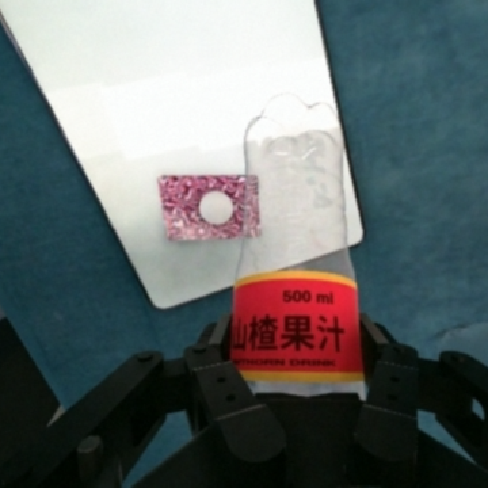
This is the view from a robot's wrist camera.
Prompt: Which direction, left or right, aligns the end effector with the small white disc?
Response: left

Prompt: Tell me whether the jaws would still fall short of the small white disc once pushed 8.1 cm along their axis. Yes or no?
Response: Yes.

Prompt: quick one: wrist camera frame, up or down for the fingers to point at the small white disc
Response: up

